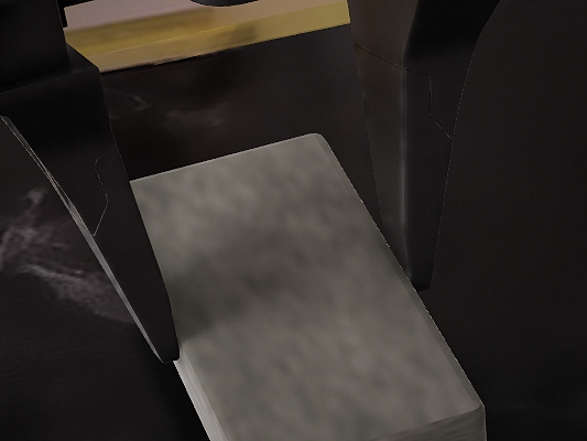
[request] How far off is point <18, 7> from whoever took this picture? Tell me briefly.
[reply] It's roughly 54.4 cm from the lens.
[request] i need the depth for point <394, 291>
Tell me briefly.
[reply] Approximately 59.0 cm.
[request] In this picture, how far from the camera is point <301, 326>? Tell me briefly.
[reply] Estimated at 58.3 cm.
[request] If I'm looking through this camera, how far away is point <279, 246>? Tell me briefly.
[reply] Its depth is about 60.5 cm.
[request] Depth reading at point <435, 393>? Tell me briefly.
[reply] It's about 56.3 cm away.
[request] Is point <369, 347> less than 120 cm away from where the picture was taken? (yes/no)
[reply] Yes
